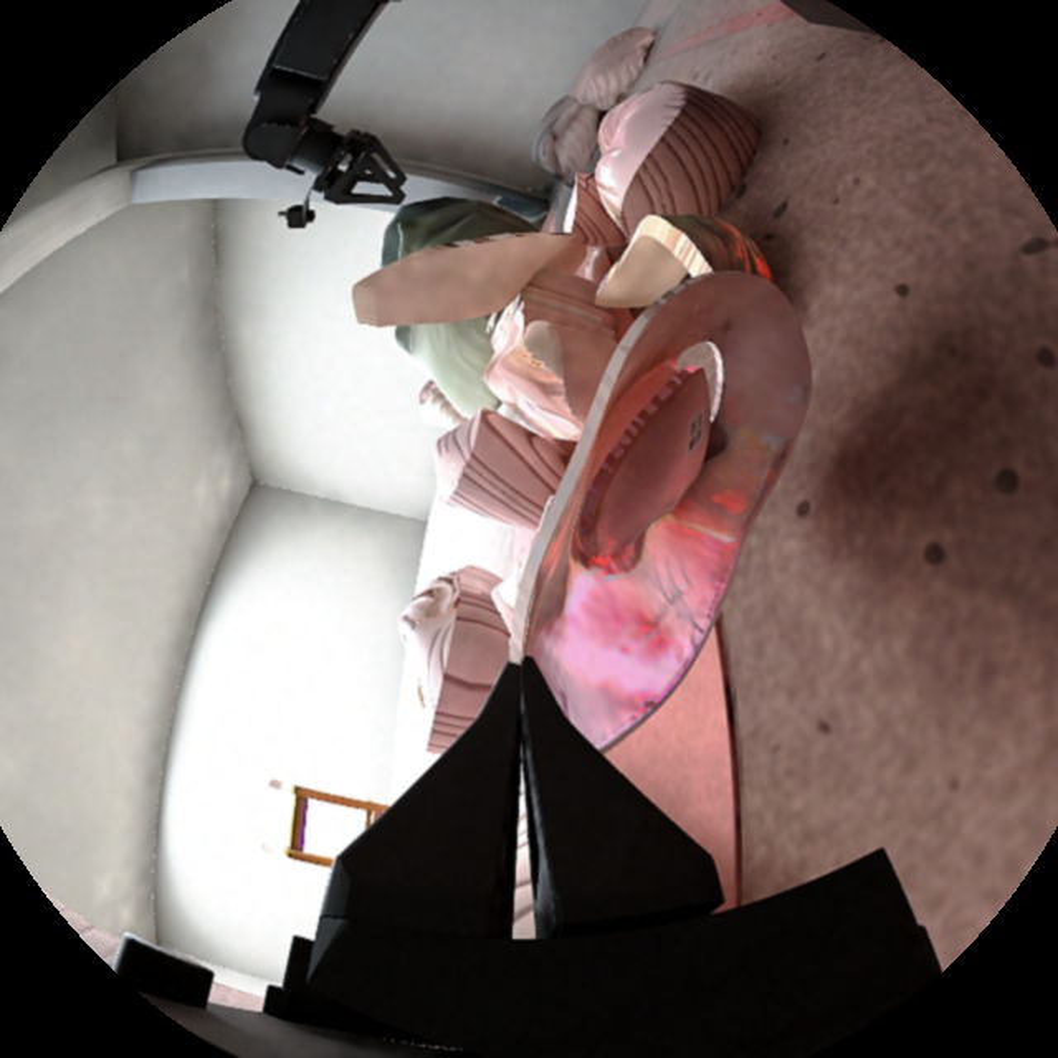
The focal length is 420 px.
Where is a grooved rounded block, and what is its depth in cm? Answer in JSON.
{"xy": [486, 450], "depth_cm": 59.5}
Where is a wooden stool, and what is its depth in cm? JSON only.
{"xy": [291, 827], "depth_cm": 85.7}
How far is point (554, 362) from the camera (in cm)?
44.3
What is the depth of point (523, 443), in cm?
61.4
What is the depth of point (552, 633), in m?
0.155
